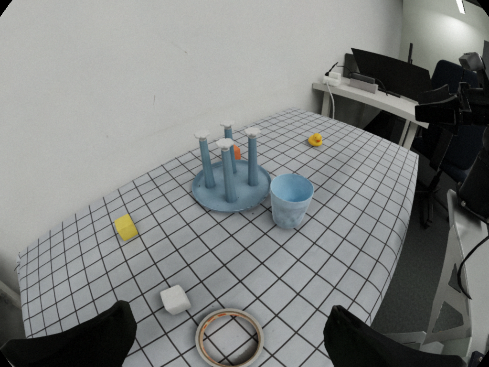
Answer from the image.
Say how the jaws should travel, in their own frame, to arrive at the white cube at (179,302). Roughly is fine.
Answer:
Move 8 cm left, 11 cm down and 14 cm forward.
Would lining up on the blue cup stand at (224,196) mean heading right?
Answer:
no
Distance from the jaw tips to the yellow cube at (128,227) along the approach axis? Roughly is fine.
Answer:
Estimated 25 cm.
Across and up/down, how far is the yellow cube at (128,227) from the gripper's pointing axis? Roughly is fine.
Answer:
The in-plane displacement from the gripper axis to the yellow cube at (128,227) amounts to 22 cm left and 5 cm down.
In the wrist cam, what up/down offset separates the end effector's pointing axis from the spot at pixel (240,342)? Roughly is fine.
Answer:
Just 16 cm down.
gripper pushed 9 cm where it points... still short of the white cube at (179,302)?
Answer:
yes
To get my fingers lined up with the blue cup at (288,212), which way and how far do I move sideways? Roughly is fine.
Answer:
I'd say 8 cm right.
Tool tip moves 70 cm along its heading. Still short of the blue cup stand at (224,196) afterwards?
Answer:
no
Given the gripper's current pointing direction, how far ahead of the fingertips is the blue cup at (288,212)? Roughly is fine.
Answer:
24 cm ahead.
